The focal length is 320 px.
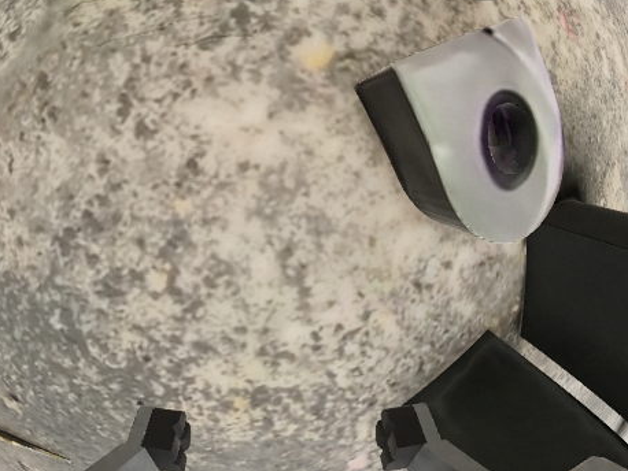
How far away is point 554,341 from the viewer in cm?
24.5

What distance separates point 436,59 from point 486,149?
6.1 centimetres

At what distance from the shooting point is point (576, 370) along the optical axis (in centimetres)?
21.3

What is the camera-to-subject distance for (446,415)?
0.244 metres

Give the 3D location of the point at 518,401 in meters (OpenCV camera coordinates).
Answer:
(0.174, 0.138, 0.204)

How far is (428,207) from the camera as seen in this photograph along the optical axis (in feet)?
0.697

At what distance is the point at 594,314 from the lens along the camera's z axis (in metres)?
0.192

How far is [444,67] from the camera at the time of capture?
153mm

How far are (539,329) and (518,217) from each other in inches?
6.50

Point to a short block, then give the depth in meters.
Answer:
[494,171], 0.176 meters

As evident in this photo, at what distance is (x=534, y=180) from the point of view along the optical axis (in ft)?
0.610

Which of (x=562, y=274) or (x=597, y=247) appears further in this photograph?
(x=562, y=274)

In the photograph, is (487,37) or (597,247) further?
(597,247)

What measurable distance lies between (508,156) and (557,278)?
0.130 metres

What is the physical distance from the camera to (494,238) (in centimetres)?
18.8

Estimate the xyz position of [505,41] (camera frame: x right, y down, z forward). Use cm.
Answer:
(13.0, -12.3, 15.7)

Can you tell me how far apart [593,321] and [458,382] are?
0.138 meters

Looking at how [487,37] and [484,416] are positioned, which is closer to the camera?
[487,37]
